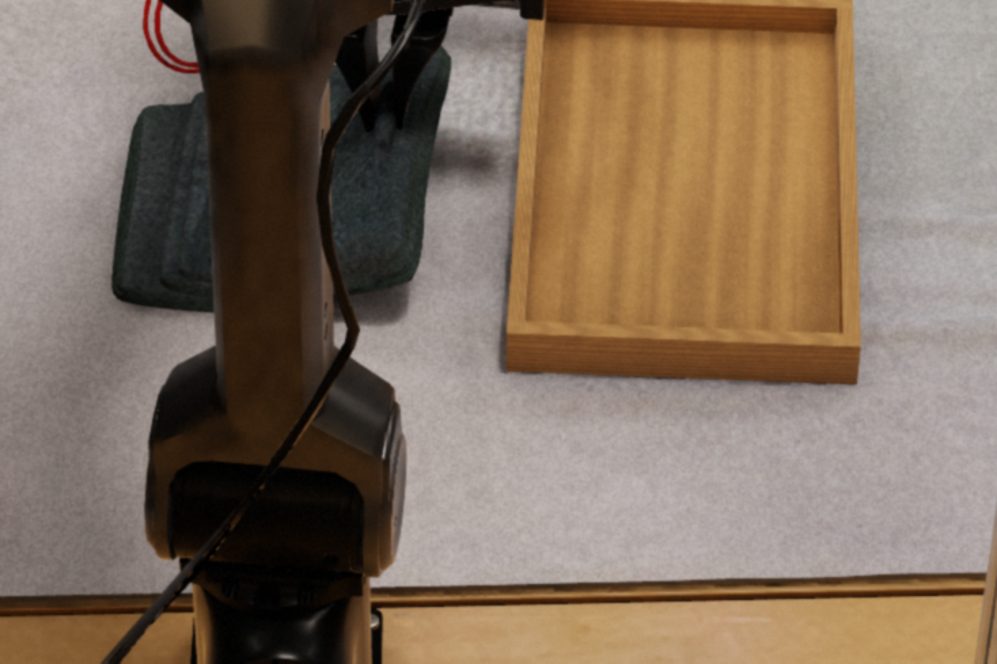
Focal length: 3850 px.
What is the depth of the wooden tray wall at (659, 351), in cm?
174.5
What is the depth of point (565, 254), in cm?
179.6
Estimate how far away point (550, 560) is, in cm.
167.2
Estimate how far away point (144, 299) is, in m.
1.77
